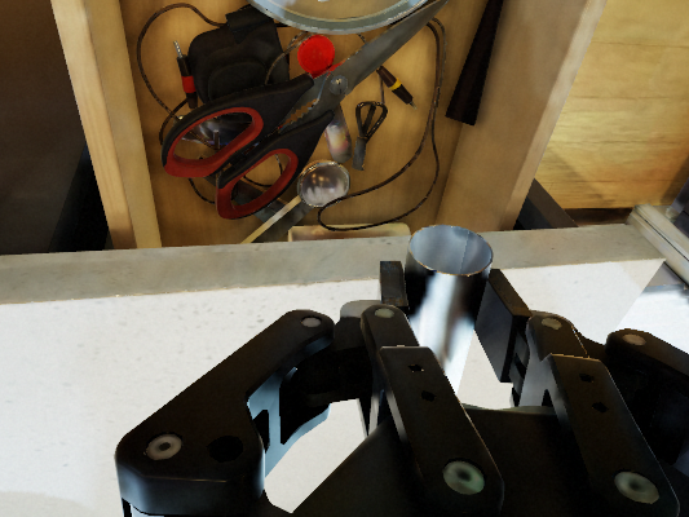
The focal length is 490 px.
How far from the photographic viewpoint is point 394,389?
0.090 metres

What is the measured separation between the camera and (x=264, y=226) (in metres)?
0.402

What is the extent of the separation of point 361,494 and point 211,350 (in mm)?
214

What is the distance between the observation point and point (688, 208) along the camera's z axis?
4.981ft

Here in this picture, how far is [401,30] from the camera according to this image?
32.2cm

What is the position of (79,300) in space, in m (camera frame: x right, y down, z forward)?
(-0.123, 0.020, 0.232)

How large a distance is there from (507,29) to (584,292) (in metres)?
0.181

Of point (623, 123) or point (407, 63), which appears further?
point (623, 123)

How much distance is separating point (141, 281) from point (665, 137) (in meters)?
1.655

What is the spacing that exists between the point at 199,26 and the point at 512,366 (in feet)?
0.918

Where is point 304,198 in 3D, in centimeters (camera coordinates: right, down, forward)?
(-3.1, -4.7, 38.4)

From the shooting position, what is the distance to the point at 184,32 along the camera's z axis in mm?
309

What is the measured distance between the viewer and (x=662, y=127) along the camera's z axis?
143.4 cm

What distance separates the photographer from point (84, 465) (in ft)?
1.064

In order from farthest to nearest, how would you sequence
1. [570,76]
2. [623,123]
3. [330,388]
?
1. [623,123]
2. [570,76]
3. [330,388]

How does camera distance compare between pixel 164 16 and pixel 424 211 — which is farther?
pixel 424 211

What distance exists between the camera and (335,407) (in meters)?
0.343
